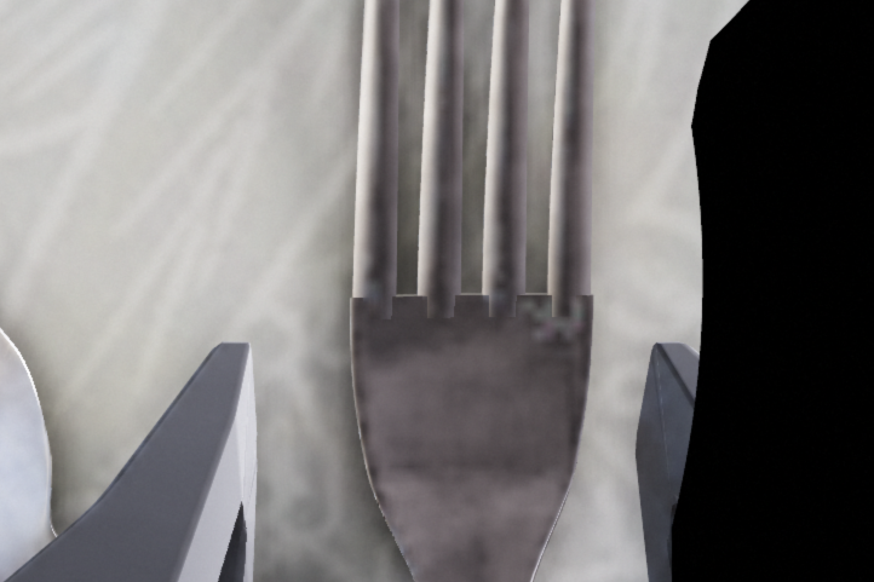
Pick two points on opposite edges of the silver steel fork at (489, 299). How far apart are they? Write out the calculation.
True span: about 2.4 cm
Edges: (349, 298), (594, 300)
Span in pixels = sqrt((594 - 349)^2 + (300 - 298)^2) = 245 px
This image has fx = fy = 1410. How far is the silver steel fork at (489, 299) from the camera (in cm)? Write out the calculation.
Depth = focal length * true span / span in pixels = 1410 * 2.4 / 245 = 13.8 cm
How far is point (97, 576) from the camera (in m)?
0.086
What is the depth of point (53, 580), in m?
0.086
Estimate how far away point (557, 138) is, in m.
0.136
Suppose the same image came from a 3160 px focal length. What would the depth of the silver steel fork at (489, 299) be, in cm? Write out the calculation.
Depth = focal length * true span / span in pixels = 3160 * 2.4 / 245 = 31.0 cm
